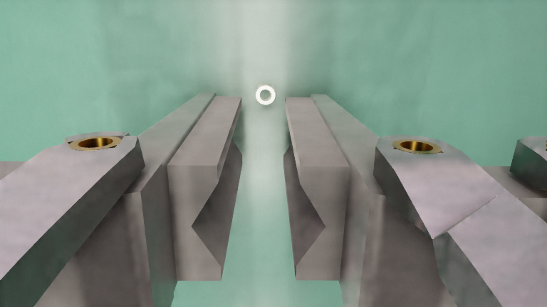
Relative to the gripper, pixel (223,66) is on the left.
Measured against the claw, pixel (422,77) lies right.
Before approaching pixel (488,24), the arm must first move 0.065 m to the right and 0.030 m up.
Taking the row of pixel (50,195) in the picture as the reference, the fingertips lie above it.
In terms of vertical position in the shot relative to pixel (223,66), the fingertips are further down.
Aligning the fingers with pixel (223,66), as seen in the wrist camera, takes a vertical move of 0.019 m up.
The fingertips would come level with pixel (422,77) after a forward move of 0.007 m.
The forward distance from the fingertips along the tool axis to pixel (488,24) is 0.007 m.
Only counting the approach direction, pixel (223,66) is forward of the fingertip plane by 0.007 m.
